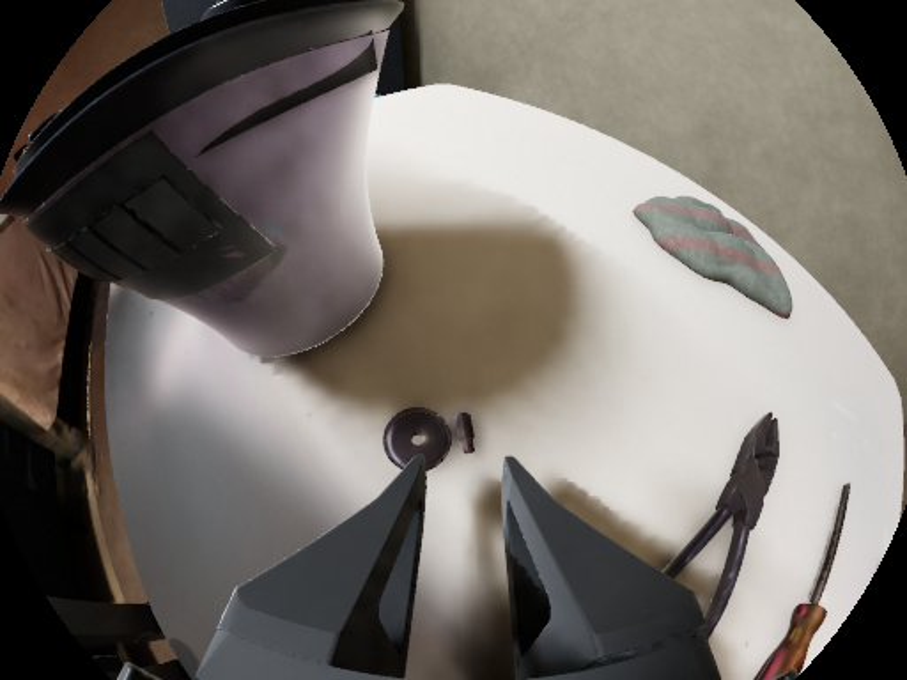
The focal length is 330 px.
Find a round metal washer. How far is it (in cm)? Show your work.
Position in the image: (392, 445)
Opposite edges: (382, 439), (451, 439)
Span in pixels = 451 − 382 = 69 px
Actual span ≈ 3.1 cm
Distance from the camera = focal length × actual span / span in pixels = 330 × 3.1 / 69 = 14.8 cm
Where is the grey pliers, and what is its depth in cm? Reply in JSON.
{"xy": [746, 516], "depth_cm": 10.1}
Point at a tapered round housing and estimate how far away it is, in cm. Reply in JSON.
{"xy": [263, 209], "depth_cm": 7.8}
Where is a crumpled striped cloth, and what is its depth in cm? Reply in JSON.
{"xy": [682, 238], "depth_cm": 20.4}
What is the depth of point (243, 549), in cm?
11.0
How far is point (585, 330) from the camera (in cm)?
17.7
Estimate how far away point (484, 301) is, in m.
0.19
